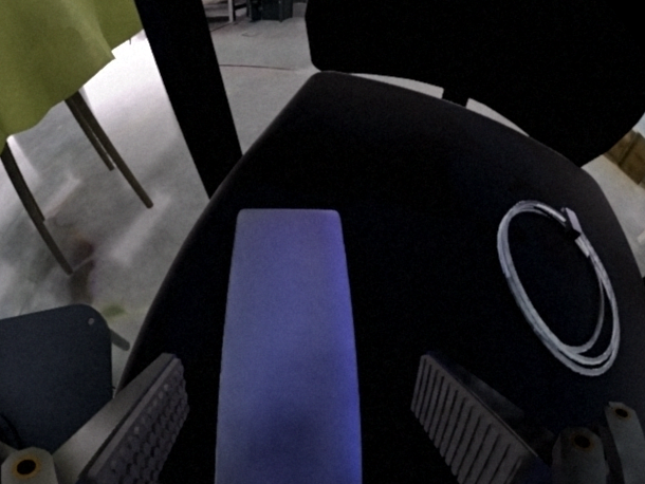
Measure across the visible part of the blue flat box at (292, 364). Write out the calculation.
Physical size ≈ 5.6 cm
Edge pixels: (220, 364), (356, 364)
Size in pixels = 356 - 220 = 136 px
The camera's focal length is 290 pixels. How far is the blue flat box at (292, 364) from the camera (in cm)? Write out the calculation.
Distance from the camera = focal length · physical size / size in pixels = 290 · 5.6 / 136 = 11.9 cm
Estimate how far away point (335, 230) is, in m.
0.15
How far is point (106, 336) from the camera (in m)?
0.35
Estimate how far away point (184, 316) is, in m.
0.14
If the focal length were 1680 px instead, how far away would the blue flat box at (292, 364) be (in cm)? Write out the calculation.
Distance from the camera = focal length · physical size / size in pixels = 1680 · 5.6 / 136 = 69.2 cm
